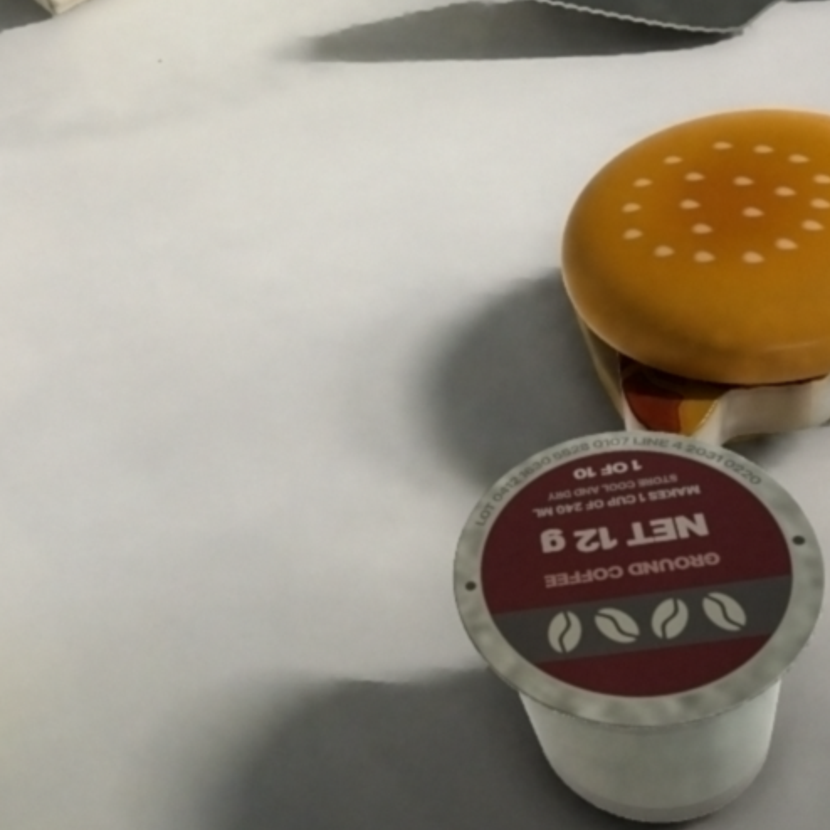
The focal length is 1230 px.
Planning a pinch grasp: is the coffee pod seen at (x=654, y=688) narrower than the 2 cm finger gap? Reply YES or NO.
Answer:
NO
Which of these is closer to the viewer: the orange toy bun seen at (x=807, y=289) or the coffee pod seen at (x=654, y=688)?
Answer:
the coffee pod
